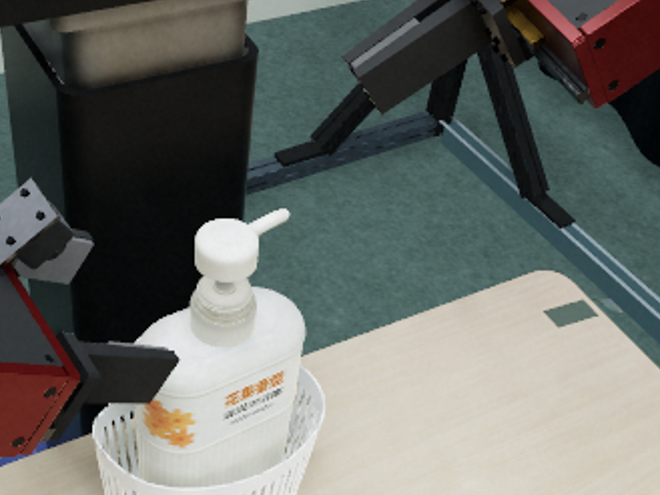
[INFO] distance camera to point <219, 269> (centimeters): 50.8
[INFO] point <219, 73> range from camera (centimeters): 79.2
[INFO] which nearer point <117, 393> or point <101, 437>: point <117, 393>
[INFO] farther object (point <73, 345> | point <7, 57>): point <7, 57>
[INFO] depth reading for point <606, 493> (centimeters): 72.9
